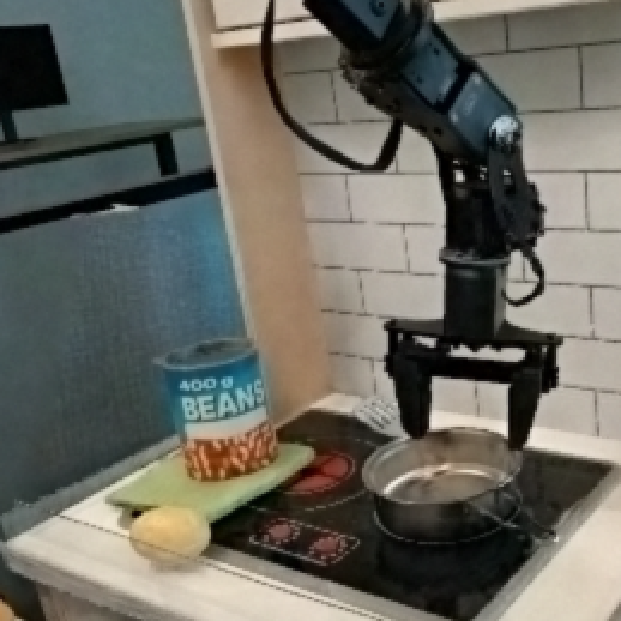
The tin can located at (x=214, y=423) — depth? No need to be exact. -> 58 cm.
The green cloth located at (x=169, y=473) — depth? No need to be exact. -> 62 cm.
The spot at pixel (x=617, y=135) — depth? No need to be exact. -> 52 cm.
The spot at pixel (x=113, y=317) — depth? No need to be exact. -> 74 cm.
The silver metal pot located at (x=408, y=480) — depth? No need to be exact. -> 56 cm.
